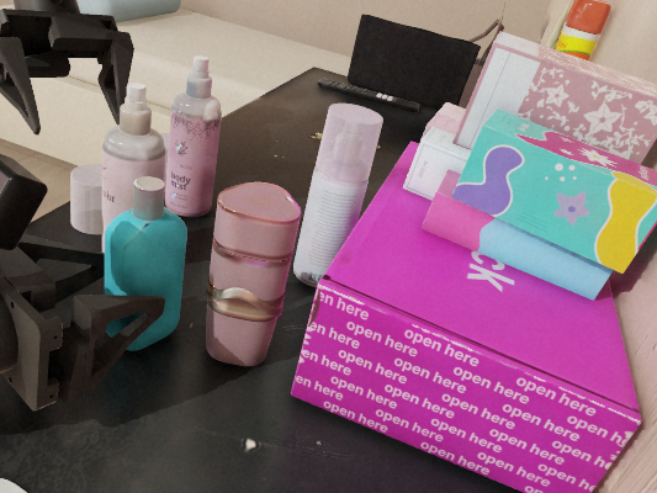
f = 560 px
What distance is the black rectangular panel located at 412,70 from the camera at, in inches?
47.1
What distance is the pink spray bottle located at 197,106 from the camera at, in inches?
22.1
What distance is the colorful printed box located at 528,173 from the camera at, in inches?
16.7
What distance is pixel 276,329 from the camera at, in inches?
19.6
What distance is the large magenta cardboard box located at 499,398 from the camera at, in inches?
14.6
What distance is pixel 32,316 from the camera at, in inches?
12.3
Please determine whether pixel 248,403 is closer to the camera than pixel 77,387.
No
